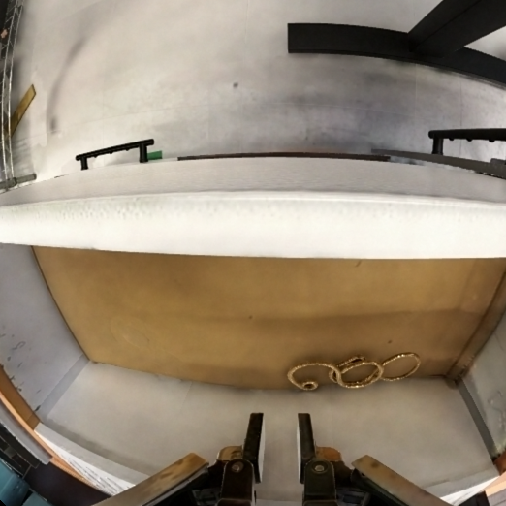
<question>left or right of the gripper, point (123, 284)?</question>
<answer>left</answer>
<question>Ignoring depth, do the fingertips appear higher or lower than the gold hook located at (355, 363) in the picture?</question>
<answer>lower</answer>
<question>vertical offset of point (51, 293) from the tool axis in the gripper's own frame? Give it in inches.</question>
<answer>up by 2.4 in</answer>
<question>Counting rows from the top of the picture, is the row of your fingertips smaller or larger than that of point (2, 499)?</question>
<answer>smaller</answer>
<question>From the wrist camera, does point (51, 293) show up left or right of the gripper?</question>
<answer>left</answer>
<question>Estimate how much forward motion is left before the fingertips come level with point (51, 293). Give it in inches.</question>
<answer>1.0 in</answer>
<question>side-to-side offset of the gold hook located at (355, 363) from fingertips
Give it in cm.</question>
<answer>right by 5.0 cm</answer>
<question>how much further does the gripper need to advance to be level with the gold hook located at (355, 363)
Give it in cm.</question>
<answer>4.0 cm</answer>
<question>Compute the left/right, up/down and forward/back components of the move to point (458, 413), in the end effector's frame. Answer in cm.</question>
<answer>right by 13.1 cm, down by 2.7 cm, forward by 1.3 cm</answer>
